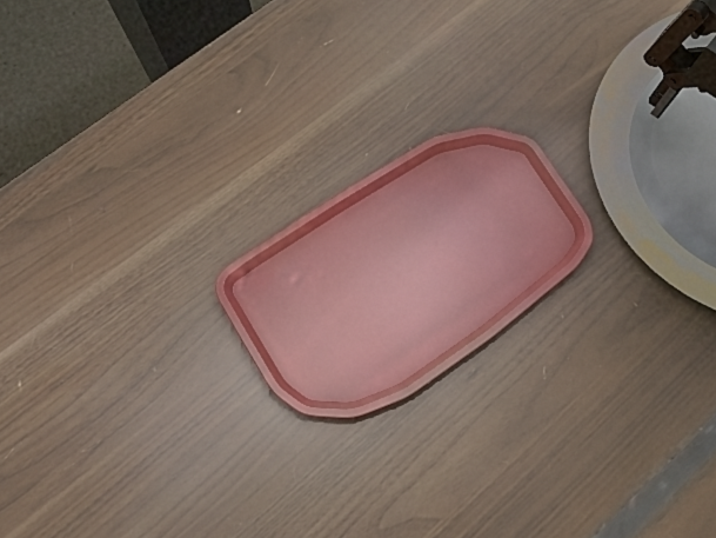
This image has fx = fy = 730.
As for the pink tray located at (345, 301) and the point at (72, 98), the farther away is the point at (72, 98).
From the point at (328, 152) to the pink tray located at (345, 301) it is 119 millimeters.
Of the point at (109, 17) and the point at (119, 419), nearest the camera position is the point at (119, 419).
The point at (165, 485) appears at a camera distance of 482 millimeters.
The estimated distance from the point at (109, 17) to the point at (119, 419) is 1362 millimeters.
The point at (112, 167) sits 551 millimeters from the camera.
